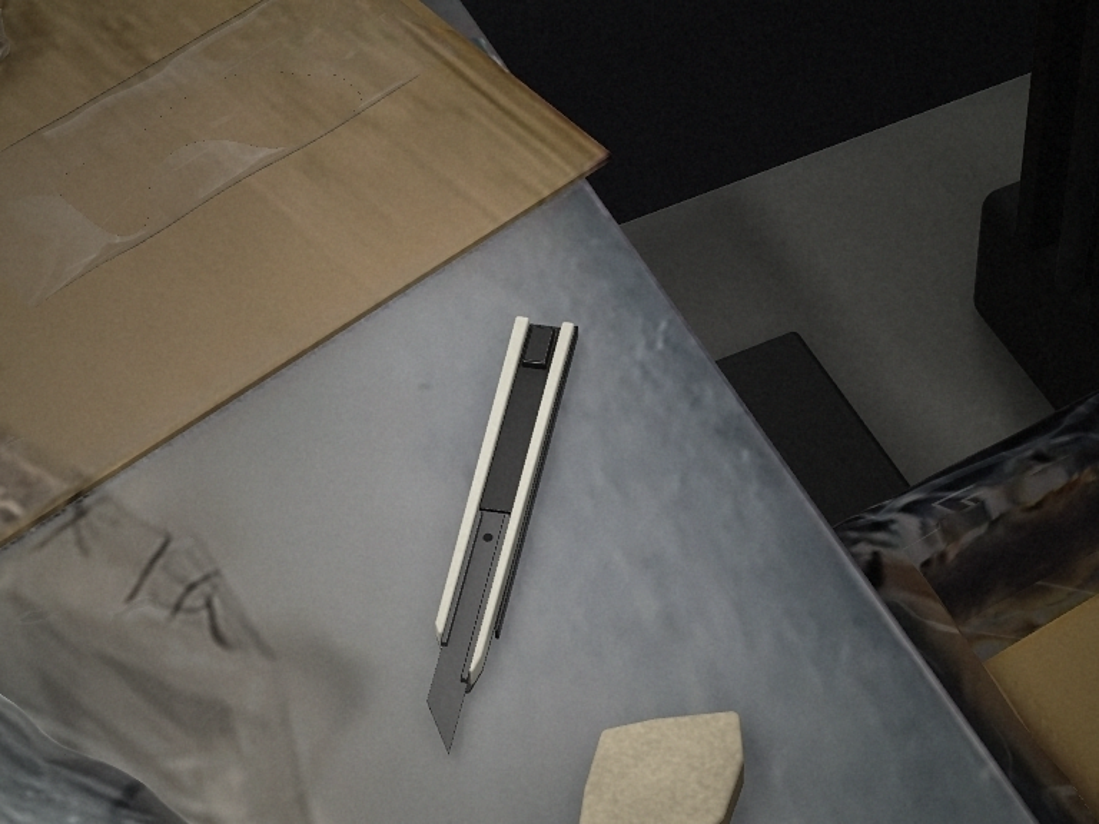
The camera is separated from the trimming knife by 39in.
